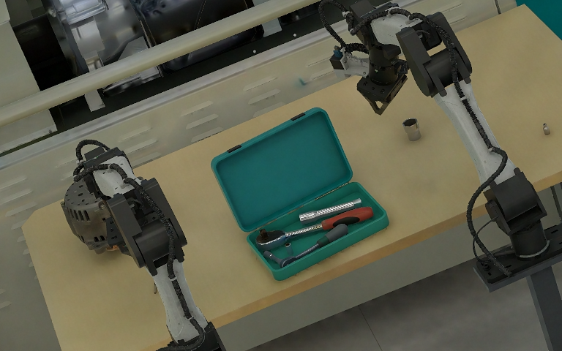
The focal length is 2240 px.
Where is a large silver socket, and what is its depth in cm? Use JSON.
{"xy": [413, 129], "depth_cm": 448.6}
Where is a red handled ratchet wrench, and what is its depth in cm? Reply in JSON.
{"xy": [272, 239], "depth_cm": 432.6}
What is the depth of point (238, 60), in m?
4.954
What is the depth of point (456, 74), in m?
3.976
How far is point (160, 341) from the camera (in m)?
4.214
